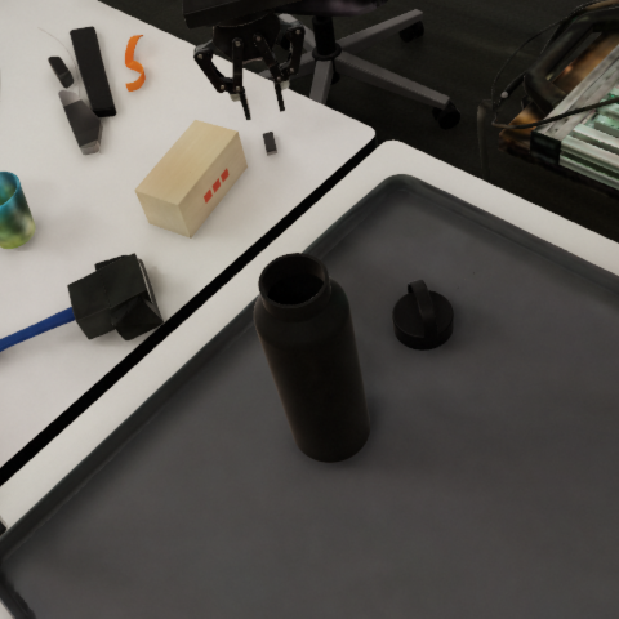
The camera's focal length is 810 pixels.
The estimated depth of the teal green cup seen at (7, 221) from the camera is 98.8 cm.
In reality, the black flask seen at (302, 307) is 7.1 cm wide.
The wooden box seen at (221, 156) is approximately 8.8 cm in width.
The distance from the camera to the wooden box seen at (221, 156) is 97.4 cm.
From the lens, the black flask seen at (302, 307) is about 57.7 cm away.
From the lens, the long black bar seen at (90, 80) is about 119.7 cm away.
